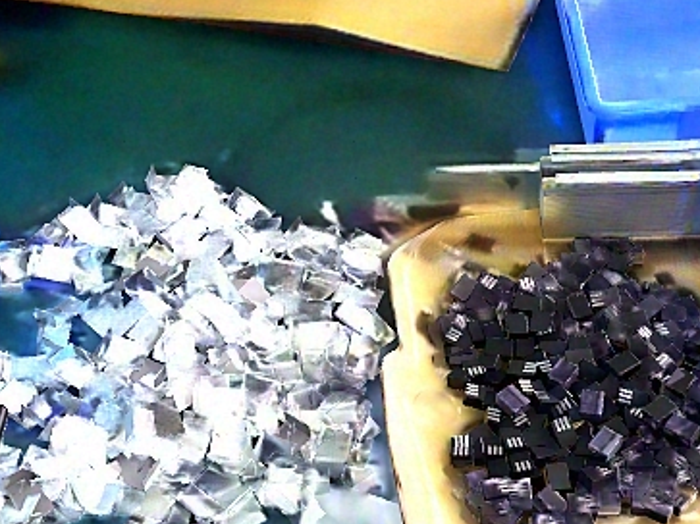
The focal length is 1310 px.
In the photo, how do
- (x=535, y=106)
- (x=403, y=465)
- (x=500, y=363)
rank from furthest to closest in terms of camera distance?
1. (x=535, y=106)
2. (x=500, y=363)
3. (x=403, y=465)

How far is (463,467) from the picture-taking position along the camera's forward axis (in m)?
0.774

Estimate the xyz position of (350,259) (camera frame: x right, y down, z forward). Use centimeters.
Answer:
(0.0, -0.2, 88.1)

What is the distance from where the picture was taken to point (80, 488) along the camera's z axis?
0.773 metres

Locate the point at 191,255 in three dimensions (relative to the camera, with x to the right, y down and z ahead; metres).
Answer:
(-0.109, -0.005, 0.899)

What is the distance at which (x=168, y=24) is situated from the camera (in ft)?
3.659

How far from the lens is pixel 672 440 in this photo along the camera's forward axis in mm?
764

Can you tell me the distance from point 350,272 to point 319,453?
143mm

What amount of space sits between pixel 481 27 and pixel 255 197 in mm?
250

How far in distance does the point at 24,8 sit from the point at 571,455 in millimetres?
663

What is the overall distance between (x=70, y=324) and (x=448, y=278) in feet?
0.839

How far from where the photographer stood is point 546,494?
29.32 inches

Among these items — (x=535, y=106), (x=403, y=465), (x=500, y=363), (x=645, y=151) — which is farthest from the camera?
(x=535, y=106)

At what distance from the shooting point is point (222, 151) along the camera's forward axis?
99.6cm

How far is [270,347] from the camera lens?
0.842 meters

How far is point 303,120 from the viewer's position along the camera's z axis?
101.3cm

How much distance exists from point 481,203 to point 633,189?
0.112 meters

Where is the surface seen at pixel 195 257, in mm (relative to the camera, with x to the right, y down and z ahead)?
(-106, -3, 898)

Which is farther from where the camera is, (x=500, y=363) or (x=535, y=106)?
(x=535, y=106)

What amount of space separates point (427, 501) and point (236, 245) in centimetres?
24.5

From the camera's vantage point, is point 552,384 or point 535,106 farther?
point 535,106

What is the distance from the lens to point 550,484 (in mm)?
749

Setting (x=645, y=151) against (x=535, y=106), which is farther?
(x=535, y=106)
